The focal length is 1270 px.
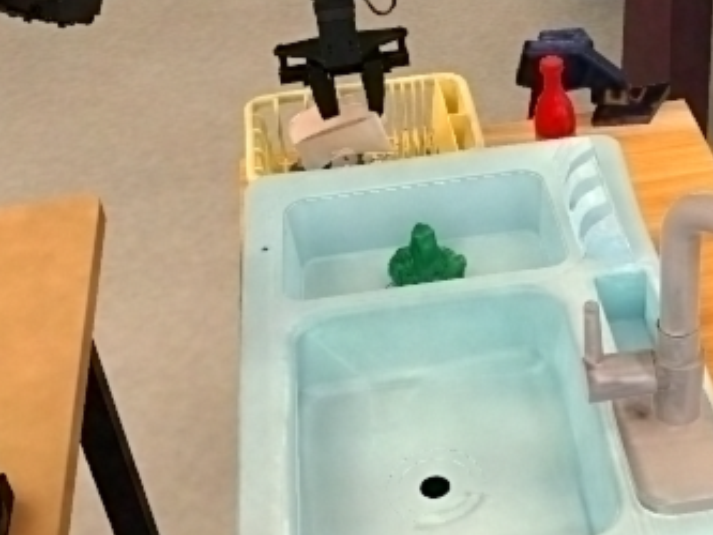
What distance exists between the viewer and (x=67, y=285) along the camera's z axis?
1044 mm

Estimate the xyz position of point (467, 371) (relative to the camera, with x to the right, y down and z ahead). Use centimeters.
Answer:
(7.2, 6.7, 81.3)

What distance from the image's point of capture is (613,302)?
2.627ft

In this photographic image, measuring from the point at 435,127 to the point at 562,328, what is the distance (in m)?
0.33

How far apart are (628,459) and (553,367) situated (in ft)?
0.49

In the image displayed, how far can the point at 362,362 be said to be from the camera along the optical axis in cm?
81.2

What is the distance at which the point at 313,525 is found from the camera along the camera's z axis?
2.400ft

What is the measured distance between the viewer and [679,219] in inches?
23.00

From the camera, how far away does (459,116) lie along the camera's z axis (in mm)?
1015

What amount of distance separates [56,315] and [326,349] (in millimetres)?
299

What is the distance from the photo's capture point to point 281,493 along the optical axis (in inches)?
26.80

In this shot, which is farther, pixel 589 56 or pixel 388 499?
pixel 589 56

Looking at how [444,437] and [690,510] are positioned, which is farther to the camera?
[444,437]

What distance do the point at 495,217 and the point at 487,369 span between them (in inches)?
5.75

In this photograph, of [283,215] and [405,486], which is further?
[283,215]

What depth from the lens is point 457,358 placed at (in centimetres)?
81.3

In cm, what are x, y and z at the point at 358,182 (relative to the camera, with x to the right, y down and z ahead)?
(0.2, -6.0, 90.6)
